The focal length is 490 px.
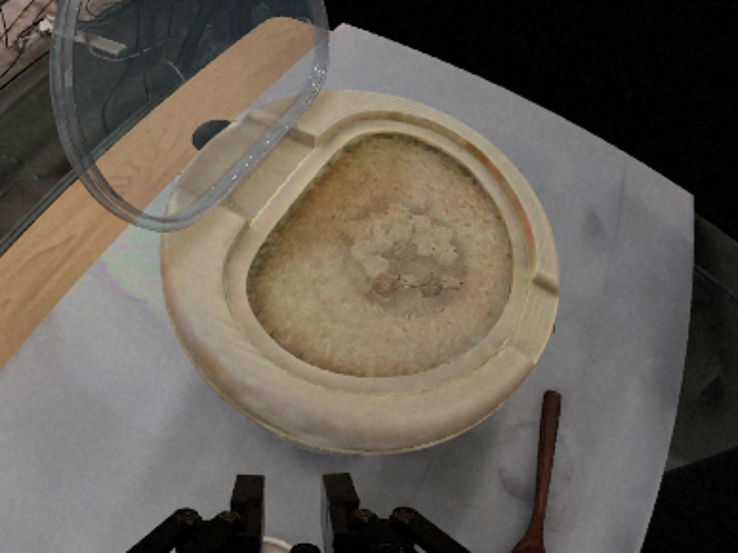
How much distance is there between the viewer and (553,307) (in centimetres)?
23.1

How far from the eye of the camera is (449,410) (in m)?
0.19

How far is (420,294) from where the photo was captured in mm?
233

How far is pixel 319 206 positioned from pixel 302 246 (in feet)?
0.08

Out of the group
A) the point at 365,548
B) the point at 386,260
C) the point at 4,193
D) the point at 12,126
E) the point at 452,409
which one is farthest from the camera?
the point at 12,126

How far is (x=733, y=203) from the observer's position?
4.610 feet

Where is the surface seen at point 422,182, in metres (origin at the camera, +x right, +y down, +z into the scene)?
(0.029, -0.050, 0.263)

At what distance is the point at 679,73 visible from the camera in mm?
1178

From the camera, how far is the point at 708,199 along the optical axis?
1460mm

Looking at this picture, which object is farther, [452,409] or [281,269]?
[281,269]

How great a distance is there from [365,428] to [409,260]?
0.289 ft

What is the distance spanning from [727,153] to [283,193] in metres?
1.64

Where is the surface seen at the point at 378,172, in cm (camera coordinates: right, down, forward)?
(0.6, -5.5, 26.0)

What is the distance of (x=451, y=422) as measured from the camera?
191mm

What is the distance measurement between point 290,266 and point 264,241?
0.02 meters

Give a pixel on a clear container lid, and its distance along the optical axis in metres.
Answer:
(195,65), 0.184 metres

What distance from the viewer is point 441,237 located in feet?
0.80

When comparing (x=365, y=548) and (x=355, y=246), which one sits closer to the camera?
(x=365, y=548)
